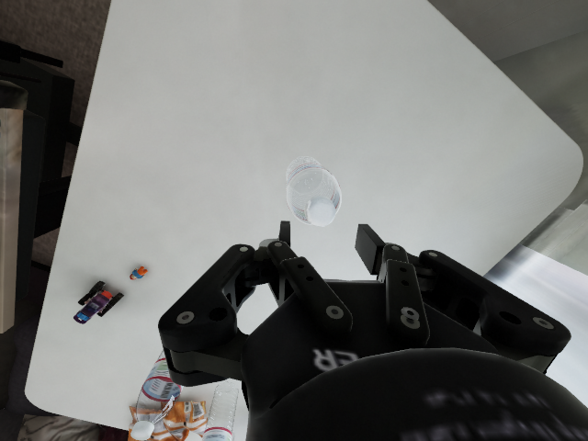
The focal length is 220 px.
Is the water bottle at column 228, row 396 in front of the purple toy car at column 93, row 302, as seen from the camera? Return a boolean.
False

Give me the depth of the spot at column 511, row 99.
344 mm.

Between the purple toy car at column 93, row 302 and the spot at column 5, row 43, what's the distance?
538 mm.

